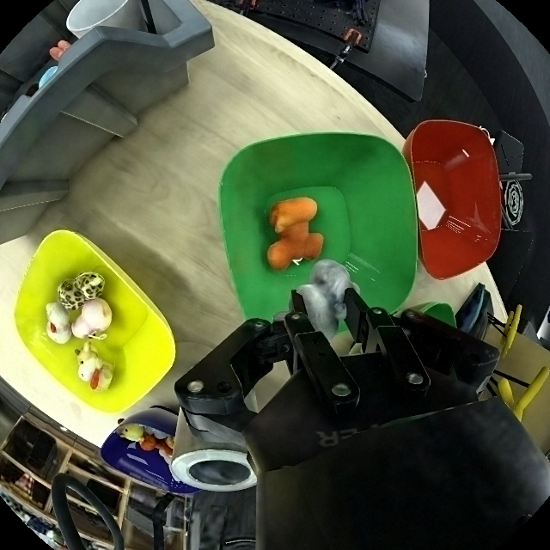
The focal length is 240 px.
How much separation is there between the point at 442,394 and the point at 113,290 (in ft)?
1.098

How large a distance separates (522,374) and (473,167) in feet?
1.405

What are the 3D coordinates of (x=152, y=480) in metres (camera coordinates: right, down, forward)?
(-0.228, 0.383, 0.296)

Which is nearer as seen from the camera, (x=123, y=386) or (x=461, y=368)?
(x=461, y=368)

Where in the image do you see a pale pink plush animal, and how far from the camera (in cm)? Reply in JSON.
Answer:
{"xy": [100, 318], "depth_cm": 23.8}

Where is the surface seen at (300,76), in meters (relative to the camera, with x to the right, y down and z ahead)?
(0.032, -0.250, 0.235)

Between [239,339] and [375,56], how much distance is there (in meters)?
0.571

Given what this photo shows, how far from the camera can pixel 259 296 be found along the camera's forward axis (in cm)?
26.0

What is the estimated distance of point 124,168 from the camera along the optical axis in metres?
0.233

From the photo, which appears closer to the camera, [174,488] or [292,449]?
[292,449]

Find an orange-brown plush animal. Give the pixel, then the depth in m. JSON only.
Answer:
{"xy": [296, 245], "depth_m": 0.262}

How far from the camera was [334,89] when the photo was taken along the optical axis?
24.5cm

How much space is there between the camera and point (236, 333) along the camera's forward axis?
106mm

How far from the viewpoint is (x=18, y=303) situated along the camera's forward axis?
6.81 inches

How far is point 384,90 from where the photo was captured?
103.1 centimetres

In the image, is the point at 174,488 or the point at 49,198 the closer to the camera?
the point at 49,198

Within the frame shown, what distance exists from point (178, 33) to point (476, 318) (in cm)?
58.1

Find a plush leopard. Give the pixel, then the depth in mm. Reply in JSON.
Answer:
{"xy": [70, 294], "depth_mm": 218}

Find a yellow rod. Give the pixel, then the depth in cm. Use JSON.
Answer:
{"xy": [509, 400], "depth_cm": 23.1}

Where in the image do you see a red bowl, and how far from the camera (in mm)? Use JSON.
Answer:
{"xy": [449, 201], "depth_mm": 313}

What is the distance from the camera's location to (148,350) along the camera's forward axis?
266mm

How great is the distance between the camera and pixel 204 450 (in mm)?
173
